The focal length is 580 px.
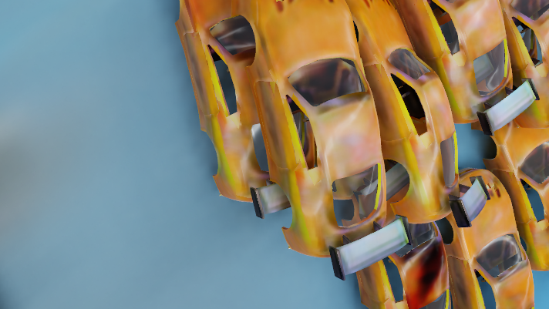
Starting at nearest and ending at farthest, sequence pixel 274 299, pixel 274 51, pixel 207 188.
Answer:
pixel 274 51 → pixel 207 188 → pixel 274 299

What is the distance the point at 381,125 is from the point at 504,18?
11.5 centimetres

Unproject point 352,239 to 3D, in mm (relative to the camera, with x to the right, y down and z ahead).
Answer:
(35, 38, 259)

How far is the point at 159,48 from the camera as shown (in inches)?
10.79

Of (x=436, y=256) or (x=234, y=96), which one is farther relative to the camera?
(x=436, y=256)

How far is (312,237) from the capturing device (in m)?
0.252

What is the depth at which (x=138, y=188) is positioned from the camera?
0.887ft

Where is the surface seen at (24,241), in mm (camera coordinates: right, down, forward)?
(-106, 37, 246)

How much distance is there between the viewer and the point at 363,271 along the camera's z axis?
0.321 metres

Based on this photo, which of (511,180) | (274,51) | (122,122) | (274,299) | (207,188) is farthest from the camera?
(511,180)

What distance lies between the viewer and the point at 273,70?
0.784 ft

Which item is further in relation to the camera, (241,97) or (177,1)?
(177,1)

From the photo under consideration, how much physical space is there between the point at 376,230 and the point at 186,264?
3.65 inches

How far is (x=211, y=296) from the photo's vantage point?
0.953 ft

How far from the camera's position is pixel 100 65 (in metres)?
0.260

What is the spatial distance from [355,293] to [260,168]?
4.49 inches

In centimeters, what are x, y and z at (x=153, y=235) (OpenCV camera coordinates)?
(-5.7, 3.8, 27.5)

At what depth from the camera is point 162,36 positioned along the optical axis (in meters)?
0.275

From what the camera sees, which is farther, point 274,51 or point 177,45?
point 177,45

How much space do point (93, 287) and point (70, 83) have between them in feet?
0.299

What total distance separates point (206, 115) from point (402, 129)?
92 mm

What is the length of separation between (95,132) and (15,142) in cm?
3.3

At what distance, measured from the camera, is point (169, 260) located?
10.97 inches
